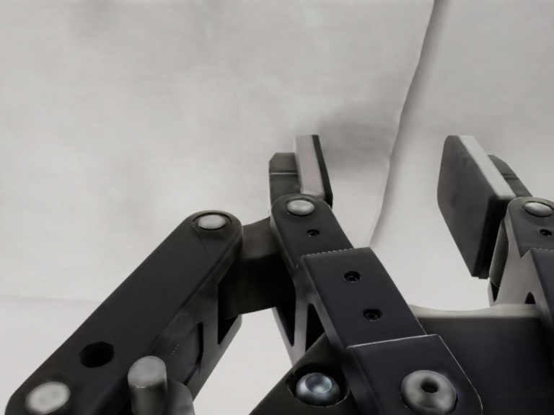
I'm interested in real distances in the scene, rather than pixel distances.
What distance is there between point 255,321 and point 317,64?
13.1 centimetres

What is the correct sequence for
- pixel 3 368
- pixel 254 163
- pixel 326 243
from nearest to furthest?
pixel 326 243
pixel 254 163
pixel 3 368

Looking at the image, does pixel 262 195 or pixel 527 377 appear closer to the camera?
pixel 527 377

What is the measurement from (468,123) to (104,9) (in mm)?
108

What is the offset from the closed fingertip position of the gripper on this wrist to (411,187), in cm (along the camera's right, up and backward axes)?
(1.7, -0.4, -3.2)

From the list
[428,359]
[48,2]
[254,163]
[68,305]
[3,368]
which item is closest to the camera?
[428,359]

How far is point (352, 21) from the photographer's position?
0.493ft

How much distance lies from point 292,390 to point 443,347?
0.075 feet

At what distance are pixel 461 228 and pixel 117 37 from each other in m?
0.098

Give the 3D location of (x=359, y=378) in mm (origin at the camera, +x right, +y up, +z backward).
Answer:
(10, -22, -78)

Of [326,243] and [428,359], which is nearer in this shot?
[428,359]

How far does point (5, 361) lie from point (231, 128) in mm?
175

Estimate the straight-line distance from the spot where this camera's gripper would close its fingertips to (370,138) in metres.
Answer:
0.010

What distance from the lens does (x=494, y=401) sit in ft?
0.273

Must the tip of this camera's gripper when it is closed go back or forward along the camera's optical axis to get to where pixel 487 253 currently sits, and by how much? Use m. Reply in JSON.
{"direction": "back", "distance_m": 0.030}

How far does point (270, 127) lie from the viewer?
17.3cm

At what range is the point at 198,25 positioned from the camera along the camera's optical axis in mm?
151

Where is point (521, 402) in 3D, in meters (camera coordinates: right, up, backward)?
(0.033, -0.027, -0.083)

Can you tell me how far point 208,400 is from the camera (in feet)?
1.002

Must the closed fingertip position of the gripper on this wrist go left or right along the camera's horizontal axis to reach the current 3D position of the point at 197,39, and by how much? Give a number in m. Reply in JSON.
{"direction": "left", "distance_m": 0.047}

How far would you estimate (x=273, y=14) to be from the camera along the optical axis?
0.149m

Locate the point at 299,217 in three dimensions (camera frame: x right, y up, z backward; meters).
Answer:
(0.004, -0.002, -0.120)

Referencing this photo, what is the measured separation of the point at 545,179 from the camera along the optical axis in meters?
0.201

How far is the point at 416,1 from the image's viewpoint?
147 millimetres

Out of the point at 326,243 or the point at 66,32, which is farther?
the point at 66,32

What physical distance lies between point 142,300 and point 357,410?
3.8 cm

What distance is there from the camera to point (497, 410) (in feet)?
0.269
